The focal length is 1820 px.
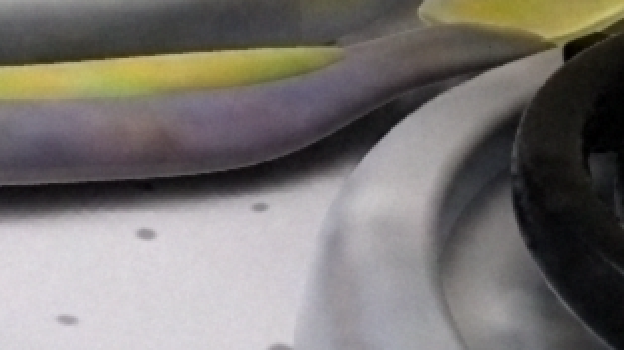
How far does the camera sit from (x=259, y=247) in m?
0.178

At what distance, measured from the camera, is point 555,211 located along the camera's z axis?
149mm

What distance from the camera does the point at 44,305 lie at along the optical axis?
6.52 inches

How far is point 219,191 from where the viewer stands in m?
0.188

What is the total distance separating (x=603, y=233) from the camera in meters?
0.145

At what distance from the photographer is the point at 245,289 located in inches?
6.71

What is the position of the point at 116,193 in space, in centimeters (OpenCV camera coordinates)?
(-2.0, 0.2, 18.6)

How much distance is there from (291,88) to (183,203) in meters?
0.019

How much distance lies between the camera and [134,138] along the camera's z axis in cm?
18.3

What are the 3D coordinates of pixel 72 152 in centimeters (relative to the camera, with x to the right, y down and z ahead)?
(-2.4, -0.2, 18.1)

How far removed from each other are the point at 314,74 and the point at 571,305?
0.196ft

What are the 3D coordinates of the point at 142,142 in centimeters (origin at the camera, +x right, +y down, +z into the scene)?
(-1.7, -0.3, 18.3)

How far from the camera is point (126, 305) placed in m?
0.167

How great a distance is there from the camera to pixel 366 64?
0.658ft

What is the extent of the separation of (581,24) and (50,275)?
8.4 centimetres
